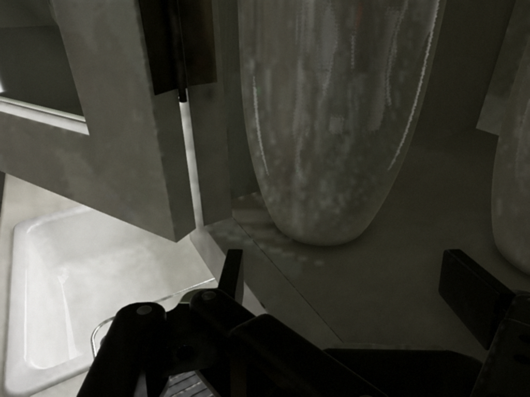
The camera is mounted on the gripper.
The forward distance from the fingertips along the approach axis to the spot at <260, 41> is 0.9 centimeters.
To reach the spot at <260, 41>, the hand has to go left.
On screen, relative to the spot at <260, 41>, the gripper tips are lower.
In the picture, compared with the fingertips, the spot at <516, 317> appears lower.
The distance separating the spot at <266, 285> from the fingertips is 3.9 centimeters.
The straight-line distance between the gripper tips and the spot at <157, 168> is 10.2 centimeters.
